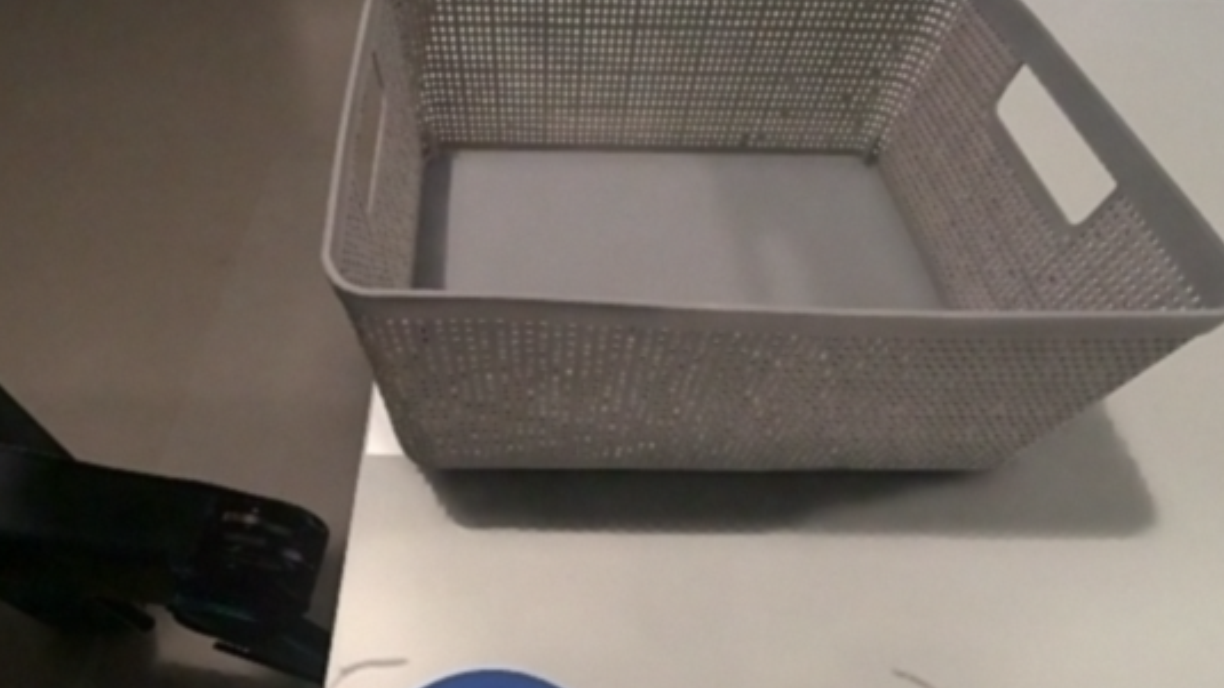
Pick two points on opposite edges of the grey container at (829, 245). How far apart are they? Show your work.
Physical span ≈ 35.6 cm
Edges: (327, 200), (1207, 223)
Span in pixels = √((1207 - 327)² + (223 - 200)²) = 880 px
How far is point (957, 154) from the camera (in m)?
0.40
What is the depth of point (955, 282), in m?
0.39
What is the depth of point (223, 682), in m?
1.01
